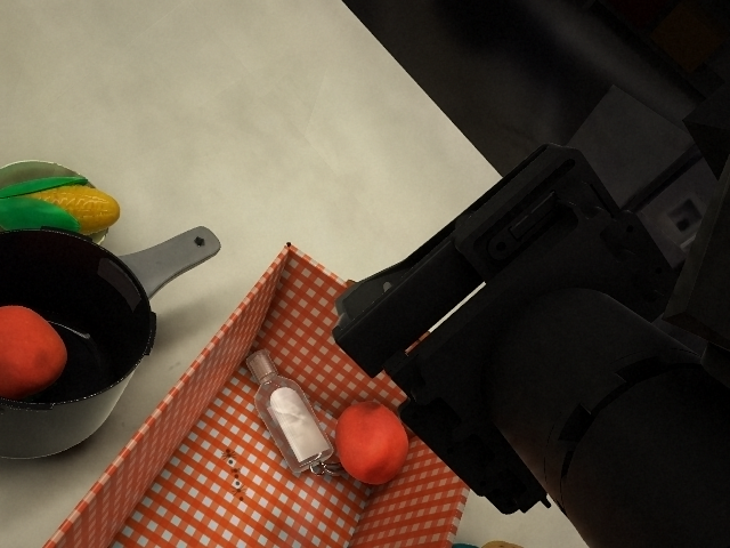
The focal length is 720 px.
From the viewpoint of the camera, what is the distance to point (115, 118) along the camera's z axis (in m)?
0.616

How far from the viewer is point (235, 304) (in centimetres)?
56.2

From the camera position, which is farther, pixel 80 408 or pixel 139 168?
pixel 139 168

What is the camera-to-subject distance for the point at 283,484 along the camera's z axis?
19.00 inches

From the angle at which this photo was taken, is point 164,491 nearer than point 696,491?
No

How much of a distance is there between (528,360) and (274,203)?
0.467 meters

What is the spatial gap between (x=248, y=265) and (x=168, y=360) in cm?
11.7

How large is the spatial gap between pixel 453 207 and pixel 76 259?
1.436 feet

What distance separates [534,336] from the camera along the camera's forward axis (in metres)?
0.212

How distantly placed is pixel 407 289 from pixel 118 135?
44.3 centimetres

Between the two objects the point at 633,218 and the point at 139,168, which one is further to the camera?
the point at 139,168

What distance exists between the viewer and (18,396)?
1.342 ft

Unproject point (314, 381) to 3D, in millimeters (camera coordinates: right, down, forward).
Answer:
(-37, 78, 524)

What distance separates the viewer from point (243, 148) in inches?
26.41

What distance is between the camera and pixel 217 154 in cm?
65.0

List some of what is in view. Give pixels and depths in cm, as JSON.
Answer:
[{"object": "red plush fruit", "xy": [370, 449], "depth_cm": 46.7}, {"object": "small clear bottle", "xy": [289, 417], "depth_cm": 49.3}]

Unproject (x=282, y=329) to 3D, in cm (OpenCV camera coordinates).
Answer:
(-5.9, 3.9, 51.3)

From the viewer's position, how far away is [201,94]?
0.687 m
